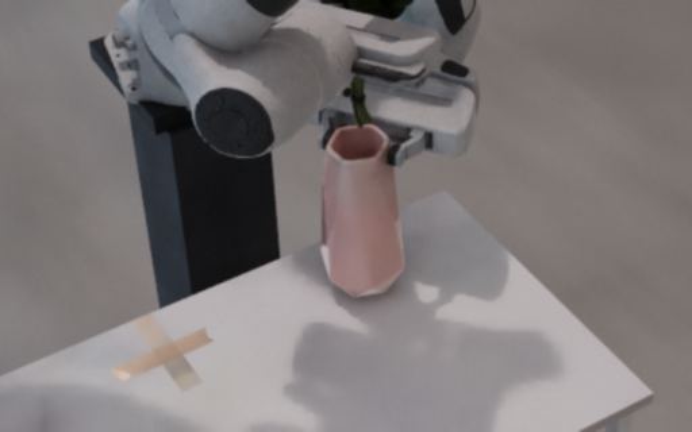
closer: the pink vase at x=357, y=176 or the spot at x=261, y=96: The spot at x=261, y=96.
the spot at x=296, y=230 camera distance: 9.6 feet.
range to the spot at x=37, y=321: 9.1 feet.
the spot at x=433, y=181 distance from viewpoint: 10.0 feet.
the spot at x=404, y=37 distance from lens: 4.7 feet.
